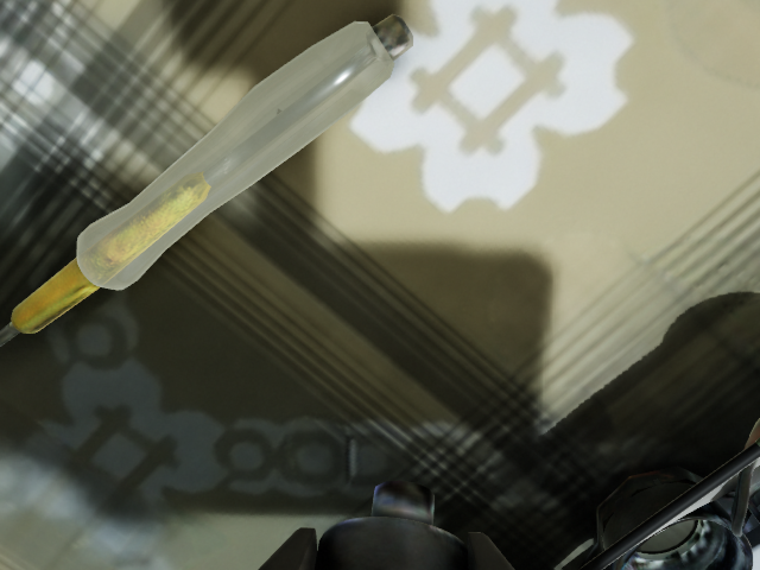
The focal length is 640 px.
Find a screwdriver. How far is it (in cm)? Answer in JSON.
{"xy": [273, 128], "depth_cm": 12.0}
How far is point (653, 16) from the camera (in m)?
0.123
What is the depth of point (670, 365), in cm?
14.7
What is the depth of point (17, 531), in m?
0.171
